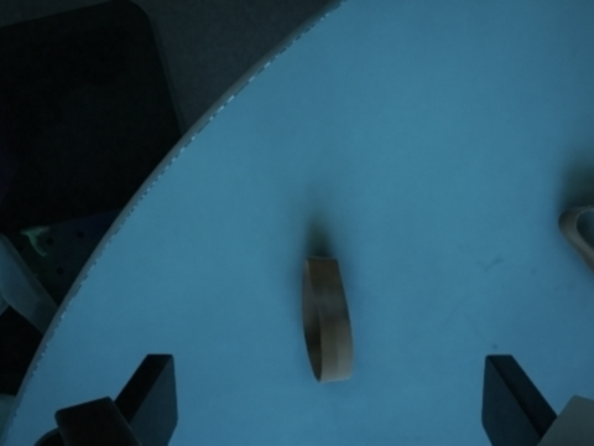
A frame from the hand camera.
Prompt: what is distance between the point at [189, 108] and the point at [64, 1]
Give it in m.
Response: 0.375 m

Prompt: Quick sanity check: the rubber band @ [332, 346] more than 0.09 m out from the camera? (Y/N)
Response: Y

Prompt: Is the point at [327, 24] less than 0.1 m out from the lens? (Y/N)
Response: N

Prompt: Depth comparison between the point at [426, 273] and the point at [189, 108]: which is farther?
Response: the point at [189, 108]

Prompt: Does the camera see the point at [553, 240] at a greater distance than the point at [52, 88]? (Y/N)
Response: N

